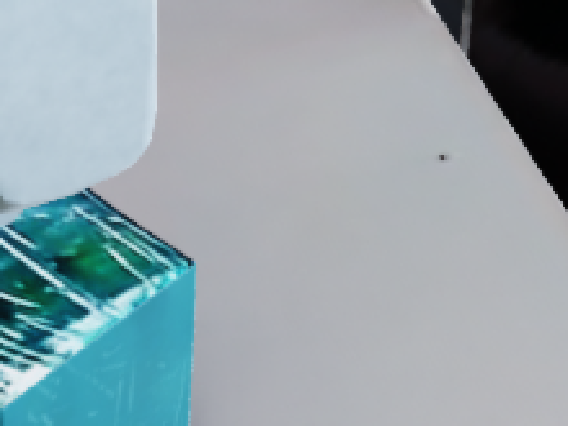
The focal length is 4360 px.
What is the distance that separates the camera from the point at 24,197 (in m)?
0.886

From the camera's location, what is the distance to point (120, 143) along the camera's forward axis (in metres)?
0.890

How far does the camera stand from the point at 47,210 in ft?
4.418

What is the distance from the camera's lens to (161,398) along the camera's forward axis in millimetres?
1365

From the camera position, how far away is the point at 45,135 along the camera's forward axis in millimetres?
878

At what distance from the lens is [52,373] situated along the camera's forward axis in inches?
51.14

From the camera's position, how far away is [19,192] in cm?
88.4

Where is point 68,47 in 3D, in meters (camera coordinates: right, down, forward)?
(-0.043, -0.033, 0.869)

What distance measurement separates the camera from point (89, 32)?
86.9 cm

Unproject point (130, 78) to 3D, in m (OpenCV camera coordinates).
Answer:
(-0.031, -0.027, 0.880)

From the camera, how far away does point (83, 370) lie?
1313 millimetres

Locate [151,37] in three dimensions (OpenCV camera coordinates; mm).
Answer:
(-27, -35, 878)
